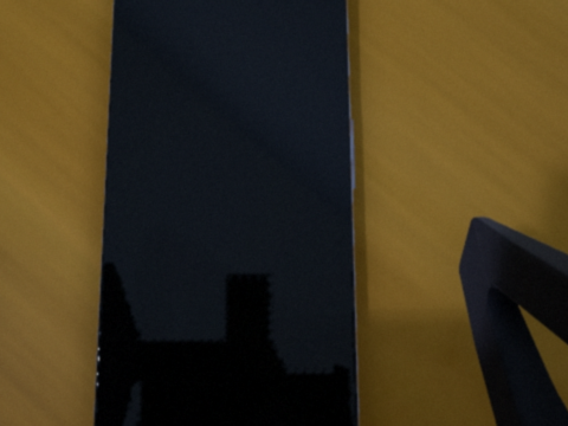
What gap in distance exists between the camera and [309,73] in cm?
17.6

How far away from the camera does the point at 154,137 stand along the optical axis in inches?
6.71

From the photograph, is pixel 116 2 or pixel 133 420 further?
pixel 116 2

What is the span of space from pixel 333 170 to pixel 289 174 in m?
0.01

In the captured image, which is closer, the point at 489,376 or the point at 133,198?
the point at 489,376

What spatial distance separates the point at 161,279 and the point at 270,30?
3.29 inches

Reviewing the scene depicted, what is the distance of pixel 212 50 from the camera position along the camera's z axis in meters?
0.18

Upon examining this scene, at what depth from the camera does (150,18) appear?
0.580 feet

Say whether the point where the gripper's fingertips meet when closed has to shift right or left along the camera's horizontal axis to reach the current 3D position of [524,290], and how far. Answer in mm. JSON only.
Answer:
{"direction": "right", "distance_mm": 51}

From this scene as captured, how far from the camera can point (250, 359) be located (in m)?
0.16

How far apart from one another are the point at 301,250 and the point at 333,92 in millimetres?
49

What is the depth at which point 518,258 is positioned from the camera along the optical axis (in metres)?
0.10

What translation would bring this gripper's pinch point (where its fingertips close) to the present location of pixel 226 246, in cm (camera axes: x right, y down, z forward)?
(-0.5, 0.4, 4.8)

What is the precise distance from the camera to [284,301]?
0.537 ft

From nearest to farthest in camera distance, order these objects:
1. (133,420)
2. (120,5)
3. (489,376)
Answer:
(489,376) < (133,420) < (120,5)

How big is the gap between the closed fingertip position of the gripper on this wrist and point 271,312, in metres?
0.05

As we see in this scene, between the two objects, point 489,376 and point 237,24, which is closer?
point 489,376

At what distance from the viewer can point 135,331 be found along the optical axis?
0.527 feet

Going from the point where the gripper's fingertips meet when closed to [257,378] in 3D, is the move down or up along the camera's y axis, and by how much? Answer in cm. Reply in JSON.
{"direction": "down", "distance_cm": 4.0}

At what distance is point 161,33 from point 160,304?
3.28 inches

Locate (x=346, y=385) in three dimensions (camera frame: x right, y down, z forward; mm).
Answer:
(17, 48, 161)

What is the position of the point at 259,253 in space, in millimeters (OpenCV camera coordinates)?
(-7, 12, 166)

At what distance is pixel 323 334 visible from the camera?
0.16m

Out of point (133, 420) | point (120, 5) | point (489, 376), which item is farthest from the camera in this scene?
point (120, 5)

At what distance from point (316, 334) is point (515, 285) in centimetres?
7.5

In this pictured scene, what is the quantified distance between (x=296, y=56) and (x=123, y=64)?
5.3cm

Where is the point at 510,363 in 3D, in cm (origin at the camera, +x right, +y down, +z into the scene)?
(4.0, 2.7, 10.2)
